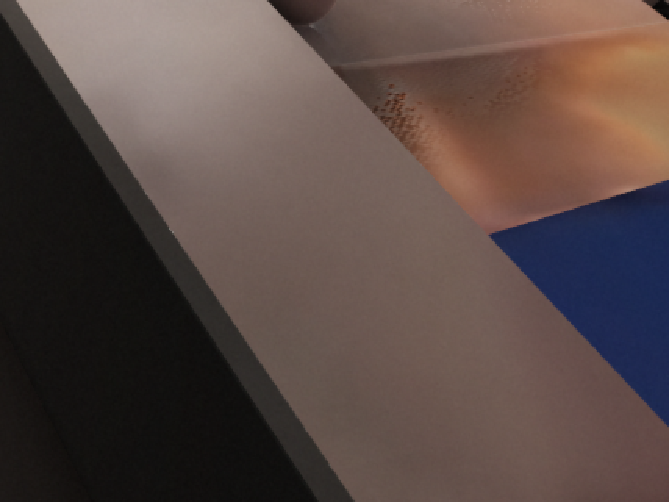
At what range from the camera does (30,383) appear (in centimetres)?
80.2

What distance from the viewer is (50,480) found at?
2.618 feet

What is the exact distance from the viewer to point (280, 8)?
3.376 ft

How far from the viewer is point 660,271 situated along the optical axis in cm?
88.8

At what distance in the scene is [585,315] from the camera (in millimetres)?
841

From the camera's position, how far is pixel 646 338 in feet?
2.73

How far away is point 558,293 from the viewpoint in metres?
0.85
